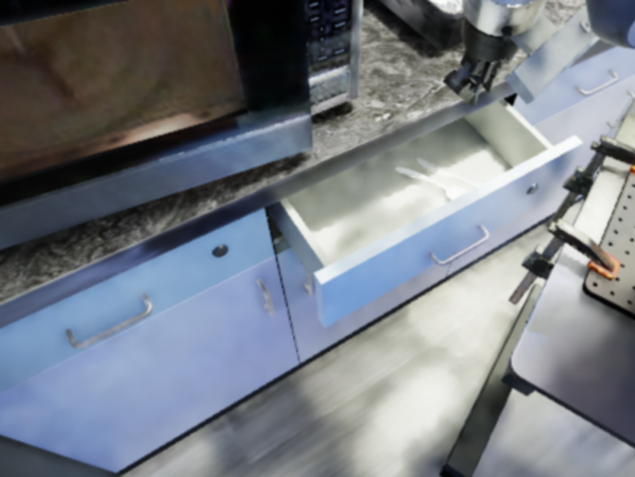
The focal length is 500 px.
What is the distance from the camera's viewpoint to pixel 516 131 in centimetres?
84.2

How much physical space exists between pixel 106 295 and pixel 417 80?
0.545 metres

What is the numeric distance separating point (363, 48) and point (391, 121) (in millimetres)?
162

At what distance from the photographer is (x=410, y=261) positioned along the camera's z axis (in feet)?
2.456

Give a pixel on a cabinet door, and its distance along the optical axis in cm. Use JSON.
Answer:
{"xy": [111, 405], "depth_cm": 94.4}

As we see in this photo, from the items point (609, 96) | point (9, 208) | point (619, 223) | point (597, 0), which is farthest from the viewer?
point (609, 96)

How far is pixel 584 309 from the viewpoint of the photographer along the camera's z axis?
63.1cm

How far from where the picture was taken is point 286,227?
78.9cm

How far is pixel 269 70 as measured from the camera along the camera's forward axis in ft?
1.807

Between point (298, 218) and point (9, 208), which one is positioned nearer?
point (9, 208)

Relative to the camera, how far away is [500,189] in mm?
724

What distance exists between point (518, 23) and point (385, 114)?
27.2cm

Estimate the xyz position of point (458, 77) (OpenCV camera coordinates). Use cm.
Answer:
(17.4, -19.4, 59.2)

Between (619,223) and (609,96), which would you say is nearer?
(619,223)

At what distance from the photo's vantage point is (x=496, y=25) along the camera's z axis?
0.492 metres

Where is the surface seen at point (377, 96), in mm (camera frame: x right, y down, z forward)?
(96, -214, 757)

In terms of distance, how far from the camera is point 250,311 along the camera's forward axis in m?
0.953

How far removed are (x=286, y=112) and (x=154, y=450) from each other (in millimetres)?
970
